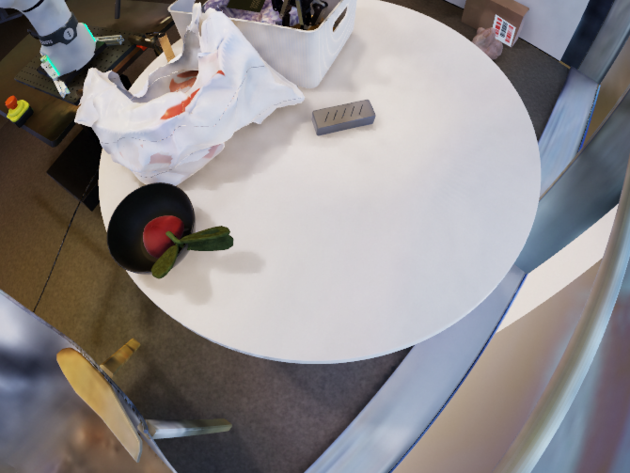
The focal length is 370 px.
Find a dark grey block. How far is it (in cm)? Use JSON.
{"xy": [333, 118], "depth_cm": 71.9}
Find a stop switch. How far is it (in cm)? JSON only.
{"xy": [14, 106], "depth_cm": 81.0}
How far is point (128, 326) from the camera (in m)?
1.303
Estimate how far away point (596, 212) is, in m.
0.825
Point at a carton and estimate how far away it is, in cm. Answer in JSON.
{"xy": [484, 15], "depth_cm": 190.2}
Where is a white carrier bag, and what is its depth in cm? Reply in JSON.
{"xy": [222, 89], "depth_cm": 59.5}
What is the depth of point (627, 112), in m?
0.583
